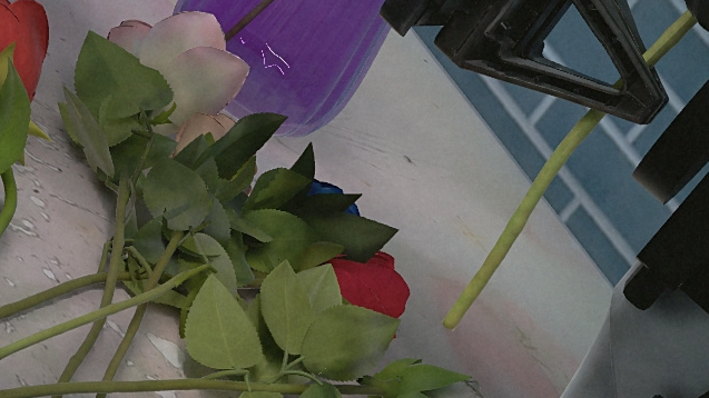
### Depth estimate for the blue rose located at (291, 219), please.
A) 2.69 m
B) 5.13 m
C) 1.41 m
C

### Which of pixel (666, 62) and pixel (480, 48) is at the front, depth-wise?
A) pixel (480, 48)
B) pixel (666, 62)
A

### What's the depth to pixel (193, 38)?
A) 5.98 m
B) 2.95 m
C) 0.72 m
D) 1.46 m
D

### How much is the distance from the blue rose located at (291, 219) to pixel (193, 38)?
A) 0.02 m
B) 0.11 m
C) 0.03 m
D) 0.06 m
B

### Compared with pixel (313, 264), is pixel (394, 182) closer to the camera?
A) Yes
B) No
B

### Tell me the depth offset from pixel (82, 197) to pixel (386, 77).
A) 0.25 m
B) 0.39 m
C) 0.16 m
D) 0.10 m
B

